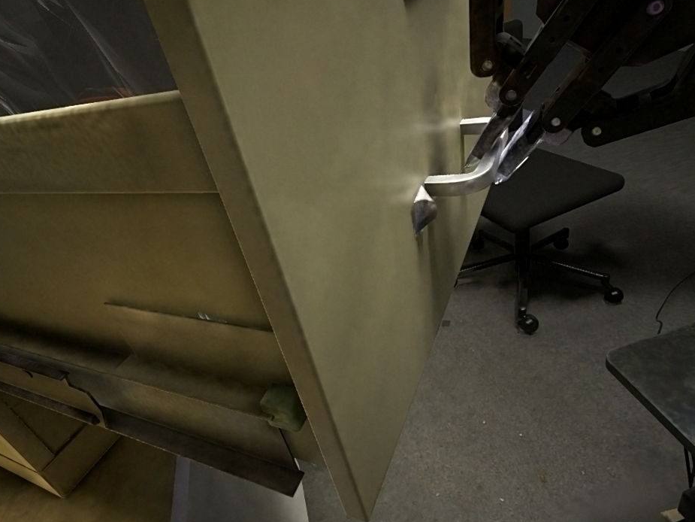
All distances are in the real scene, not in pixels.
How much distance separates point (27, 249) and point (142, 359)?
0.074 meters

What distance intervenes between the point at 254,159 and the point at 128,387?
198 mm

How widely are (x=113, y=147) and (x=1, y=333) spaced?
0.707 feet

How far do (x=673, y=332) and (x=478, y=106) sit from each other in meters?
0.470

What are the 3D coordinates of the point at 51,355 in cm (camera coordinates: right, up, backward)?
(-16.2, -5.2, -24.1)

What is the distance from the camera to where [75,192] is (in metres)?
0.153

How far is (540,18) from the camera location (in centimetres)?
20.0

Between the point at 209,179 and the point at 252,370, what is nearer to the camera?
the point at 209,179

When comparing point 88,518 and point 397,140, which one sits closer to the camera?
point 397,140

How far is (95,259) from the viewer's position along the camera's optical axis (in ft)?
0.602

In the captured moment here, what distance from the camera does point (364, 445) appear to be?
0.180m

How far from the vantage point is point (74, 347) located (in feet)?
0.795

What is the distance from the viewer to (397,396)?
0.213 meters

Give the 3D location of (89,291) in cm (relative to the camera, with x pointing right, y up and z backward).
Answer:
(-11.9, -1.4, -20.3)

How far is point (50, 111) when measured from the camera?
0.445 ft

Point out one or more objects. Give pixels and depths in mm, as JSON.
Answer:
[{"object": "chair", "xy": [547, 190], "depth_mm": 1514}]

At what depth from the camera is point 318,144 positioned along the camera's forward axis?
5.18 inches

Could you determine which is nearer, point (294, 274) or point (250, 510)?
point (294, 274)
